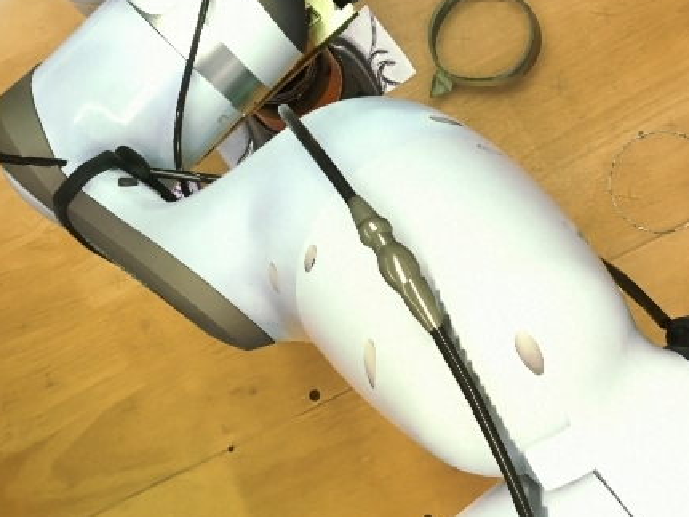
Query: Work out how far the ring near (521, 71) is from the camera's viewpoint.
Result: 1.25 m
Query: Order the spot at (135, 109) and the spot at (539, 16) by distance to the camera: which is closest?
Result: the spot at (135, 109)
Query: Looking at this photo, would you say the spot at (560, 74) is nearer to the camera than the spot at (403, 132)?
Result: nope
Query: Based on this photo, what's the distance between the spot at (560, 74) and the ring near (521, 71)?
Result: 0.03 m
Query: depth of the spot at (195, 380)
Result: 1.27 m
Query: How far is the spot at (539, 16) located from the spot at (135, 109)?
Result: 0.53 m
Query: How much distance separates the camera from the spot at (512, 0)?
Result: 1.27 m
